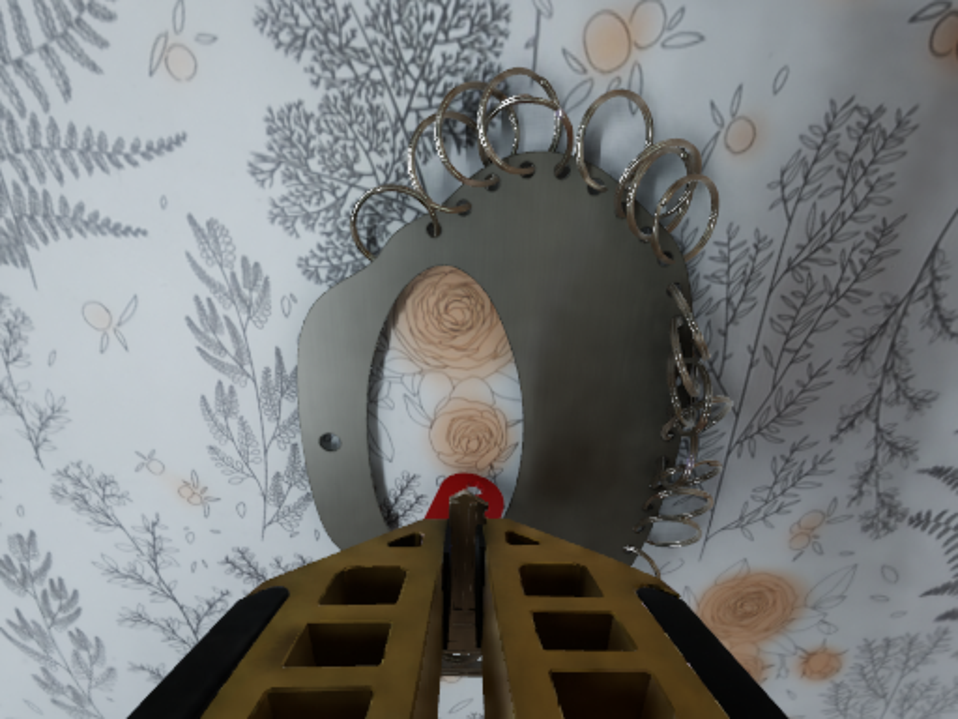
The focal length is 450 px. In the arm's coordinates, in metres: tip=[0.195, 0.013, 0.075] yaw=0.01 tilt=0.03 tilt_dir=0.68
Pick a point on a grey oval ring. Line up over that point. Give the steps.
Grey oval ring: pixel (595, 467)
Spot straight below the gripper: (465, 407)
Error right in the picture: about 0.044 m
Error up in the picture: about -0.018 m
Picture right, in the arm's axes = (cos(yaw), sin(yaw)) = (cos(0.01), sin(0.01)) = (1.000, 0.010)
Picture up, in the arm's axes = (-sin(yaw), cos(yaw)) = (-0.010, 1.000)
Move = error right * picture right + error up * picture up = 0.044 * (1.000, 0.010) + (-0.018) * (-0.010, 1.000) = (0.044, -0.018) m
Goal = tip + move = (0.195, 0.013) + (0.044, -0.018) = (0.239, -0.005) m
Length of the move = sqrt(0.044^2 + (-0.018)^2) = 0.048 m
Already lined up (within 0.02 m)? 0.048 >= 0.02, so no
